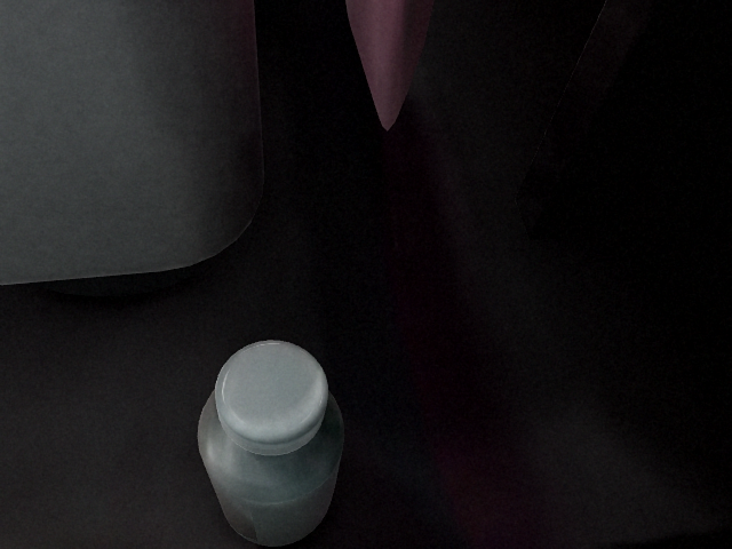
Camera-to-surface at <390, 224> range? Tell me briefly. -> That's 0.437 m.
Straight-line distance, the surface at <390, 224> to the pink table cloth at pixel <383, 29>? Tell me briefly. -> Looks like 0.226 m.
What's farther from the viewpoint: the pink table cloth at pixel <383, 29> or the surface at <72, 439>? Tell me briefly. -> The surface at <72, 439> is the farther one.
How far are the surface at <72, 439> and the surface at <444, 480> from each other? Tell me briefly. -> I'd say 0.204 m.
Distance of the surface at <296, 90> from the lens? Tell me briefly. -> Its depth is about 0.503 m.
